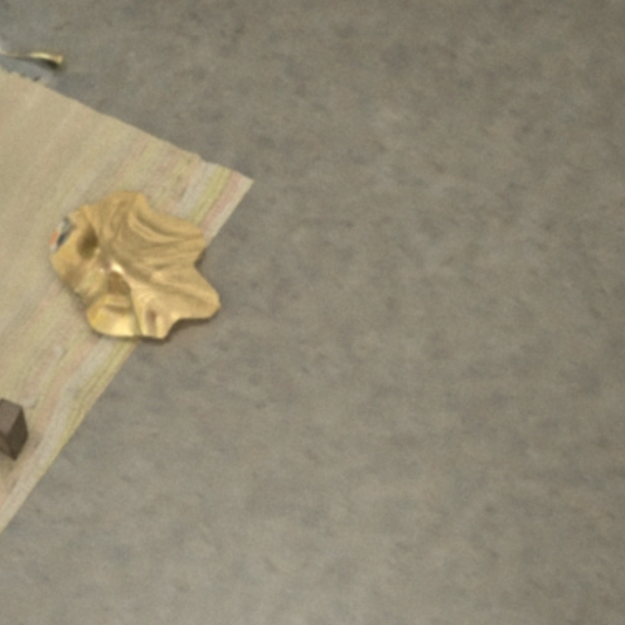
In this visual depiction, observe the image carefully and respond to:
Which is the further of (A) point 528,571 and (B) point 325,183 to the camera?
(B) point 325,183

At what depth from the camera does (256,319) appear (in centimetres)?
398.1

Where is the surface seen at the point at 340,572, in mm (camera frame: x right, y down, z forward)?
(29, 270, 3821)

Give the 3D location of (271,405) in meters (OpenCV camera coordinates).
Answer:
(-0.044, 0.099, 3.925)

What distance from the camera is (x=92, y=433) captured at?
391.4 centimetres

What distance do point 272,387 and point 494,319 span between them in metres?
0.253

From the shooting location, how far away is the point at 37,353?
156.06 inches

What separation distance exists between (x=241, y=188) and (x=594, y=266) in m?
0.400

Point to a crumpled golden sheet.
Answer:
(155,269)

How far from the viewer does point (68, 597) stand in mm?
3814

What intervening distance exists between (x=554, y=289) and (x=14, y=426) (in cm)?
61.0

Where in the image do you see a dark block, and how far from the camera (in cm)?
(15, 436), 386.3 cm

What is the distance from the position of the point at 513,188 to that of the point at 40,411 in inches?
22.89

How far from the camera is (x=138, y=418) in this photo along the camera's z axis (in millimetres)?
3922

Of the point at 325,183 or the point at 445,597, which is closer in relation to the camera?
the point at 445,597

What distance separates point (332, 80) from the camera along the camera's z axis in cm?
413.9

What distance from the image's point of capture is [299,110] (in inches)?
162.18

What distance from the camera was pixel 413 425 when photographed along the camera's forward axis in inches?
153.86

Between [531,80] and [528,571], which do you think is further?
[531,80]
